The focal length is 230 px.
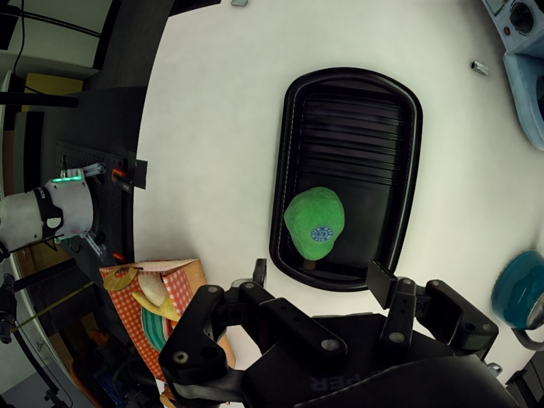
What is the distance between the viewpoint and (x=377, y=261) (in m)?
0.148

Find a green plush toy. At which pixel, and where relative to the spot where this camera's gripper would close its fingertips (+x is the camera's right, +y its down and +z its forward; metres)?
(317, 211), offset (0.009, -0.041, 0.044)

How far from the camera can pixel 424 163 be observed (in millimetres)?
225

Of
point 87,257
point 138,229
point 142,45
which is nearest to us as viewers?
point 138,229

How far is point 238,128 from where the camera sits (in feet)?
0.939

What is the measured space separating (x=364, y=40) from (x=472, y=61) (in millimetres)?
153

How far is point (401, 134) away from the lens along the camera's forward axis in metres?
0.226

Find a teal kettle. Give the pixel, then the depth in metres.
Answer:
(517, 288), 0.162 metres

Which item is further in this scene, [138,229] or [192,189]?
[138,229]

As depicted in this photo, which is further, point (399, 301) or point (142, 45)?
point (142, 45)

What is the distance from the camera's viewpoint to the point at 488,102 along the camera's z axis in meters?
0.178

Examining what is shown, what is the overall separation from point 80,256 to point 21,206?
0.400 metres

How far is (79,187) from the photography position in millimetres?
404

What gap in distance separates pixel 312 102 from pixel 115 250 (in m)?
0.542

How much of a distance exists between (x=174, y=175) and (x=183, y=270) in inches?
5.73

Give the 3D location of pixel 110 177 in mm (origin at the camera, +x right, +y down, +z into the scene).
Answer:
(-370, -60, 430)

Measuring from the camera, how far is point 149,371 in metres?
1.099

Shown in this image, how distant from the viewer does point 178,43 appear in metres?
0.291

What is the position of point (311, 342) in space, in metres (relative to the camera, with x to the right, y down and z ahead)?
(0.013, 0.046, 0.066)
